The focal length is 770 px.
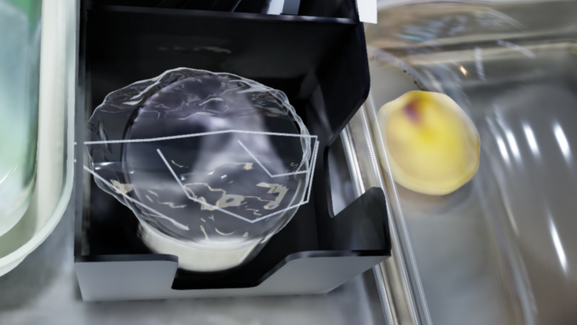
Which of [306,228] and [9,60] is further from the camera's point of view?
[306,228]

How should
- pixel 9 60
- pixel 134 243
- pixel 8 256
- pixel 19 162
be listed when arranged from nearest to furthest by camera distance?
pixel 8 256
pixel 19 162
pixel 9 60
pixel 134 243

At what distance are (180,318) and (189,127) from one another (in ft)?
0.38

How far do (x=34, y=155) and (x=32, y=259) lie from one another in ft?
0.34

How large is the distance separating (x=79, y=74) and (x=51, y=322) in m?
0.14

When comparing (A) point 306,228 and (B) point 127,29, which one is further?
(A) point 306,228

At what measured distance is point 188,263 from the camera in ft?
1.30

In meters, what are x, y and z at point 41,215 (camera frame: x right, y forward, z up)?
(-0.128, 0.397, -0.027)

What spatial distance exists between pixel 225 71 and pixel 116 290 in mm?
136

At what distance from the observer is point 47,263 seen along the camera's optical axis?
42.4cm

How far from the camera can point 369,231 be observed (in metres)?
0.38

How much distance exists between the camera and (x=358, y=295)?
0.46 metres

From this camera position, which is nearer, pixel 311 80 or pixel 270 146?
pixel 270 146

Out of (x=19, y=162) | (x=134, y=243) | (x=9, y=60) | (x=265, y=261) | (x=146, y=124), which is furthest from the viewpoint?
(x=265, y=261)

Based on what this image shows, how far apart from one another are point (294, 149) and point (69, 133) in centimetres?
11.6

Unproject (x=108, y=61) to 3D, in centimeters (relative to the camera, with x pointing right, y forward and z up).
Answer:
(-9.8, 41.6, 5.5)

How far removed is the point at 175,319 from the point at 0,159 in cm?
14.7

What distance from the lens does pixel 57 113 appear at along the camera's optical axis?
358 millimetres

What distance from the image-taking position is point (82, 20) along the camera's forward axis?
0.36 meters

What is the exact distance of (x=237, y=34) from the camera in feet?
1.31

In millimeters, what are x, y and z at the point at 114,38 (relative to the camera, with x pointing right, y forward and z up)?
(-90, 394, 64)

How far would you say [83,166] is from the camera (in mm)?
343

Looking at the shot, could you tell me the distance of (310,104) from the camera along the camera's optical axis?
0.48 m
